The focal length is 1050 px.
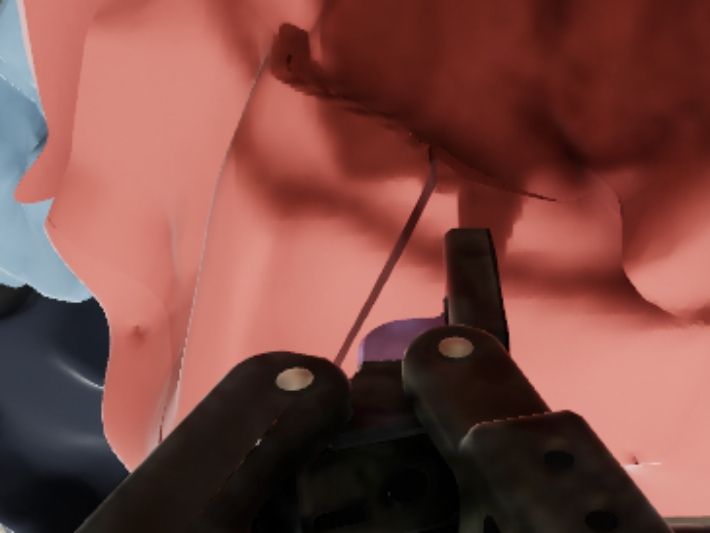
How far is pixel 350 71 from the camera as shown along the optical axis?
18.3 centimetres

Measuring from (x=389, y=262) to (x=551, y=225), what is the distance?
1.18 inches

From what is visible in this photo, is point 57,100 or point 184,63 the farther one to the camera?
point 57,100

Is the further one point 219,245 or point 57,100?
point 57,100

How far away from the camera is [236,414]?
11.1cm

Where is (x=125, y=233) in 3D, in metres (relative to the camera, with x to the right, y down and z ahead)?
(-0.052, -0.008, 0.245)

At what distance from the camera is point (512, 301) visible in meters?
0.190

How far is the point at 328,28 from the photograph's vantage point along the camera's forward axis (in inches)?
7.19

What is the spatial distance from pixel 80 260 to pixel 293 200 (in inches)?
3.59

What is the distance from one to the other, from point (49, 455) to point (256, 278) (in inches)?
13.05

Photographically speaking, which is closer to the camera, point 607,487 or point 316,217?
point 607,487

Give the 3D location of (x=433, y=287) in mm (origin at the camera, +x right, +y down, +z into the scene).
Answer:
(14, 4, 187)

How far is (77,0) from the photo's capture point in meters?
0.232

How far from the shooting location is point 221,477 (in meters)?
0.101

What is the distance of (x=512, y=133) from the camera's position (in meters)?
0.182

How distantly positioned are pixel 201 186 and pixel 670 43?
99 mm

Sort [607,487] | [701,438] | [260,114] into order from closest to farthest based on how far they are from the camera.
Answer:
[607,487] → [260,114] → [701,438]

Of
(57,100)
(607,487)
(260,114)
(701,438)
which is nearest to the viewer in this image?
(607,487)

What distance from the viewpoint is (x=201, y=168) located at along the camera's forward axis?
0.709ft

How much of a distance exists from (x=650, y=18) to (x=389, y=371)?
7.7 cm

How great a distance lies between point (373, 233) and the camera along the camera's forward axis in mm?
184

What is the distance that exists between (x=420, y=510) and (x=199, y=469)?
0.032 metres

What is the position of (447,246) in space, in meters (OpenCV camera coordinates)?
(0.014, -0.003, 0.156)
